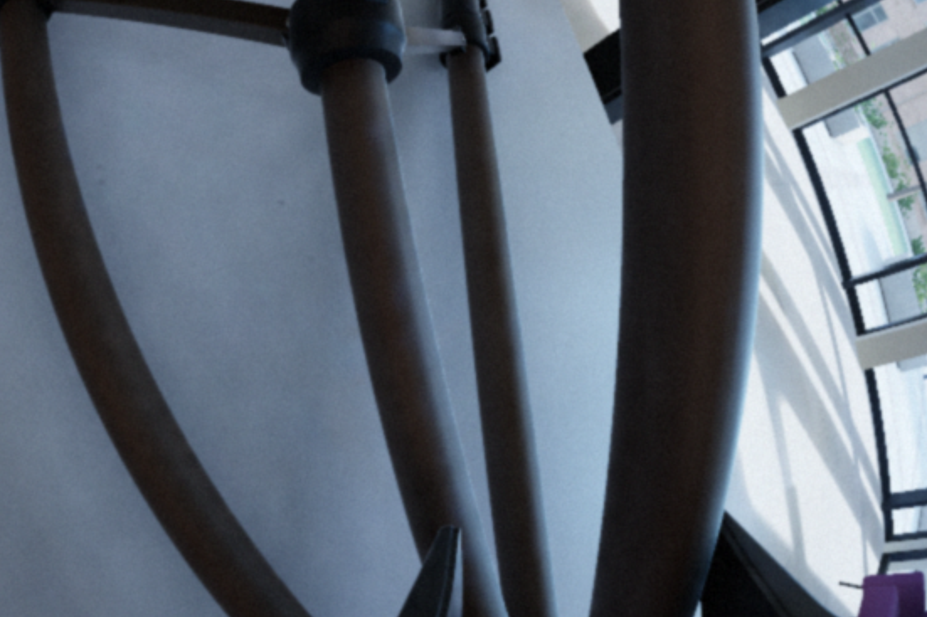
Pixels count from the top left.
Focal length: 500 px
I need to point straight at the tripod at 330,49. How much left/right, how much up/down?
Left: 0.055 m, then up: 0.092 m.
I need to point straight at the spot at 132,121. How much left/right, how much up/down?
Left: 0.149 m, then up: 0.086 m.
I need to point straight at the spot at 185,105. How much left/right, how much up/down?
Left: 0.135 m, then up: 0.093 m.
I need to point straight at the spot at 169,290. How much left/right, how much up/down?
Left: 0.125 m, then up: 0.026 m.
